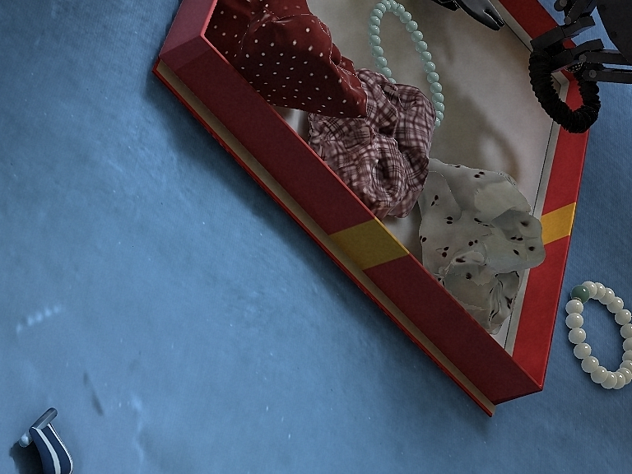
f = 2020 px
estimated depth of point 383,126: 40.8 in.
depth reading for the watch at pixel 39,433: 31.8 in.
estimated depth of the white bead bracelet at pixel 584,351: 45.3 in.
